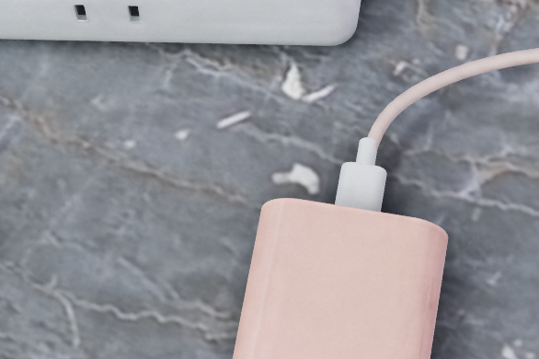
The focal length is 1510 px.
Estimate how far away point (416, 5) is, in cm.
37.8
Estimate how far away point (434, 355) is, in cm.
34.9
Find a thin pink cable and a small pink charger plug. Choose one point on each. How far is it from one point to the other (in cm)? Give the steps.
Thin pink cable: pixel (481, 64), depth ≈ 35.5 cm
Small pink charger plug: pixel (319, 264), depth ≈ 32.7 cm
Difference across the image ≈ 6.2 cm
Depth difference = 35.5 - 32.7 = 2.8 cm
Straight-line distance = √(difference across the image² + depth difference²) = √(6.2² + 2.8²) = 6.8 cm
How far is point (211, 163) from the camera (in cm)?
36.4
